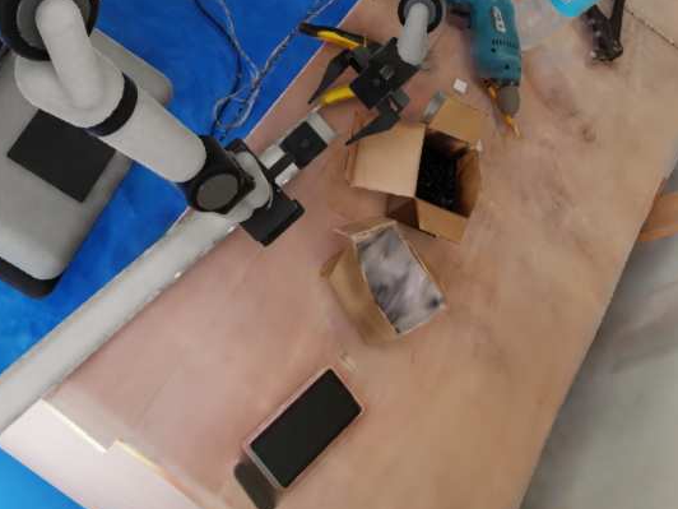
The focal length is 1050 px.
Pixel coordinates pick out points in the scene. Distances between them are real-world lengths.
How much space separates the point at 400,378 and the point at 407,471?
125mm

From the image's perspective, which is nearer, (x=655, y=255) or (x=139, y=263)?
(x=139, y=263)

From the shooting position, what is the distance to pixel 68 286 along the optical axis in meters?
2.01

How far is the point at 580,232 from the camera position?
5.554 feet

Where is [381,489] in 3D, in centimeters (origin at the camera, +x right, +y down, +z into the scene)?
(5.6, 30.8, 139.2)

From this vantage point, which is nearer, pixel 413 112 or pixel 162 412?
pixel 162 412

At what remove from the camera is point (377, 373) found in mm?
1436

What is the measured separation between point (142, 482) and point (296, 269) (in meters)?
0.45

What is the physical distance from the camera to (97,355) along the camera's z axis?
4.164 feet

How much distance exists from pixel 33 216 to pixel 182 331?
606mm

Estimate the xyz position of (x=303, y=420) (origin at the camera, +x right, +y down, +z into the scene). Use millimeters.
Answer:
(-44, 210, 1346)

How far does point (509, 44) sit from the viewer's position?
165.3 cm

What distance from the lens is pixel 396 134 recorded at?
4.870 ft

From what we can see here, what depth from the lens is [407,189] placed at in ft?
4.75

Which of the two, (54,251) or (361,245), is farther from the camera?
(54,251)

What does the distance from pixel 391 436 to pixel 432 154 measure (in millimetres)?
409

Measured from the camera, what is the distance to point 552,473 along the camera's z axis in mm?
2032
